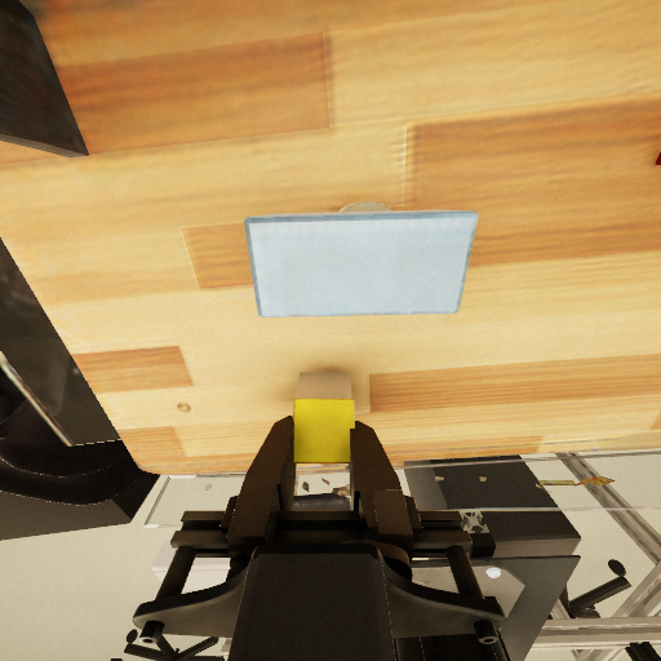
- does the surface at (21,248) sit closer to the lens than the blue block near (319,257) does
(yes/no)
- no
- Tell me how far into the scene the yellow roof block near (313,418) sits, measured from the camera.
- Around 4.8 inches.
- Report the point-to-point distance between the blue block near (319,257) and the yellow roof block near (313,418).
- Best guess: 3.2 inches.
- farther from camera: the surface at (58,455) than the surface at (372,642)? (yes/no)
- yes
